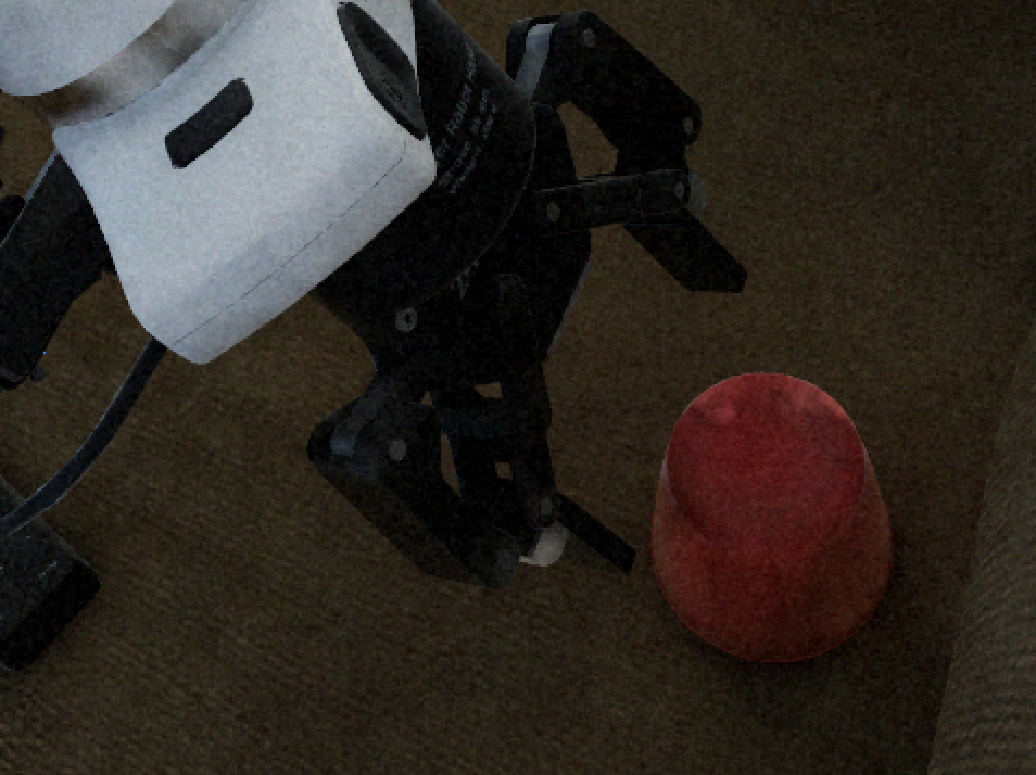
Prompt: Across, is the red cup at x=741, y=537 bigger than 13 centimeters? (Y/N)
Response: N.

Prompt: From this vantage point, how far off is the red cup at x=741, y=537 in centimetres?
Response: 45.4 centimeters.

